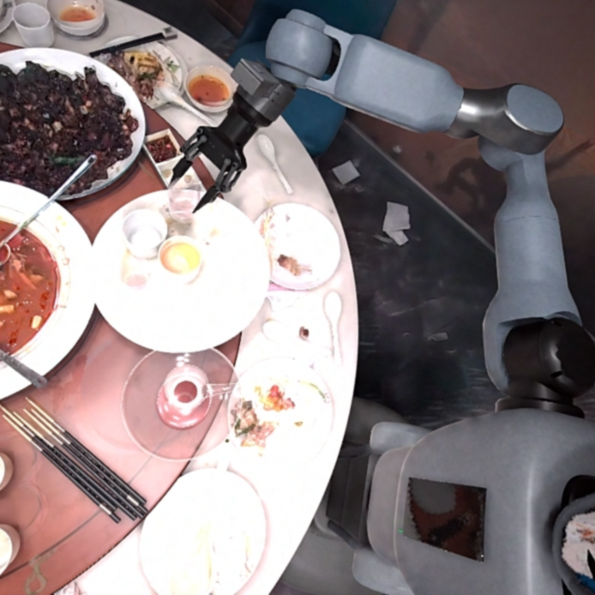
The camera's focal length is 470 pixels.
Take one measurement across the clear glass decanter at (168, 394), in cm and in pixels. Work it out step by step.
Actual size ≈ 20.0 cm
Endpoints: (129, 375), (234, 427)
Size in pixels = √((234 - 129)² + (427 - 375)²) = 117 px
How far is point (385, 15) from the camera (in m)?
1.505
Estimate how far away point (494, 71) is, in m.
1.570
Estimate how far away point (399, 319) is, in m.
1.963
